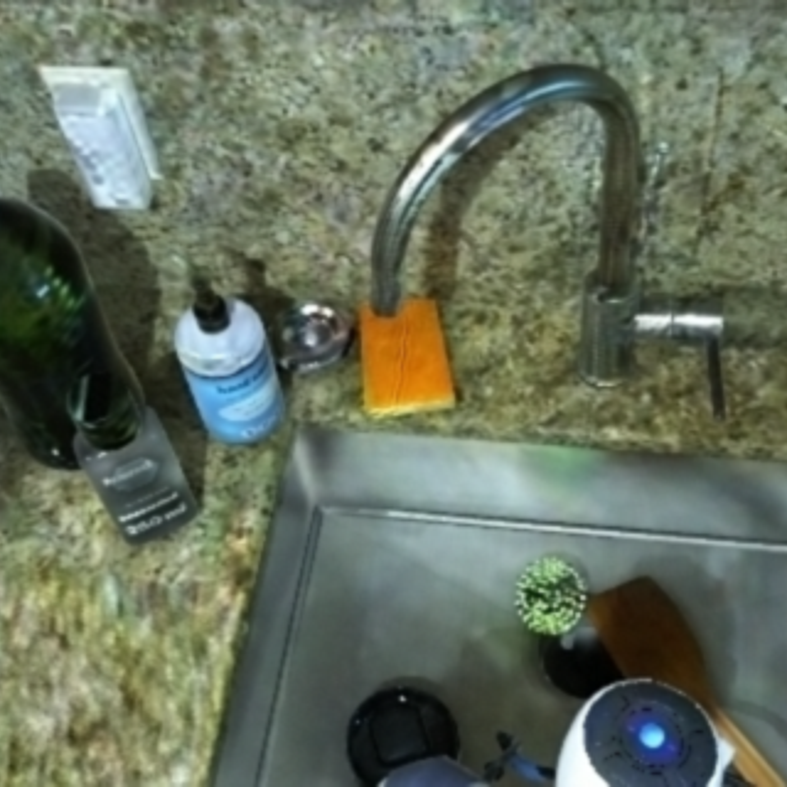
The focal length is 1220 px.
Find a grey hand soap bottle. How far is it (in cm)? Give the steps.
Pixel: (166, 498)
Endpoints: (98, 494), (176, 459)
Apparent size = √((176 − 98)² + (494 − 459)²) = 85 px
True size ≈ 6.2 cm
Depth = focal length × true size / apparent size = 1220 × 6.2 / 85 = 89.0 cm
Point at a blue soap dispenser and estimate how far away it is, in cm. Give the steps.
Pixel: (239, 414)
Endpoints: (189, 385), (272, 360)
Apparent size = √((272 − 189)² + (385 − 360)²) = 87 px
True size ≈ 6.7 cm
Depth = focal length × true size / apparent size = 1220 × 6.7 / 87 = 94.0 cm
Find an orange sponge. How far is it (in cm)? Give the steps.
Pixel: (392, 375)
Endpoints: (361, 361), (447, 355)
Apparent size = √((447 − 361)² + (361 − 355)²) = 86 px
True size ≈ 7.3 cm
Depth = focal length × true size / apparent size = 1220 × 7.3 / 86 = 103.6 cm
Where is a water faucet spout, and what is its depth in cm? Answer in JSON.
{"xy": [443, 141], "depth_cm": 71.3}
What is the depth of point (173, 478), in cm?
92.2
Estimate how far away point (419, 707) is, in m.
1.030
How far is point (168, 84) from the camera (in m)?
0.913
